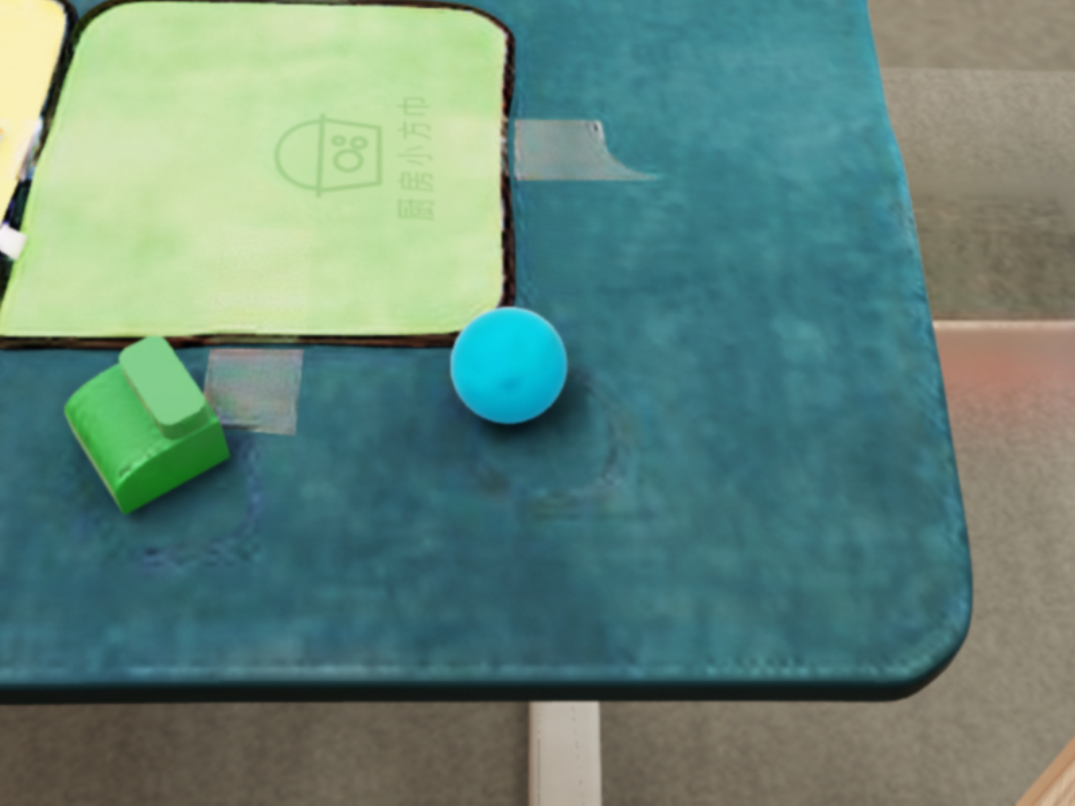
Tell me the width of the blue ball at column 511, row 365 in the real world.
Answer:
About 62 mm across.
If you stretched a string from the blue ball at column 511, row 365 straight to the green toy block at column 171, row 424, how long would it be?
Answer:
Somewhere around 176 mm.
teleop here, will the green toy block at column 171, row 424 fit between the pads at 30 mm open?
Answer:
no
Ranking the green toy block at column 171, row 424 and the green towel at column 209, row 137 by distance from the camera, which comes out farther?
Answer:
That's the green towel.
